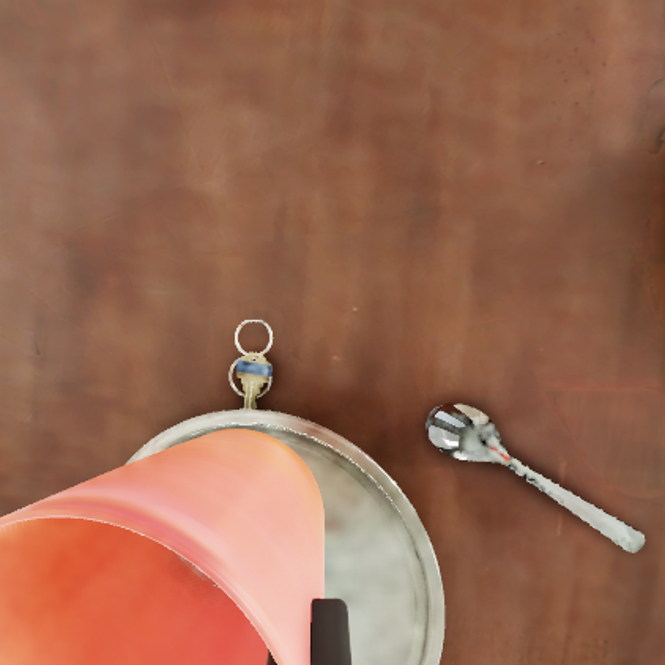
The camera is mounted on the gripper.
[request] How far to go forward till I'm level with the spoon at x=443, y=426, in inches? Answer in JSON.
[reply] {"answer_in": 5.6}
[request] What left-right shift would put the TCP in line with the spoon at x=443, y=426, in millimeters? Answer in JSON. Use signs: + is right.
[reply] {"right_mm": 68}
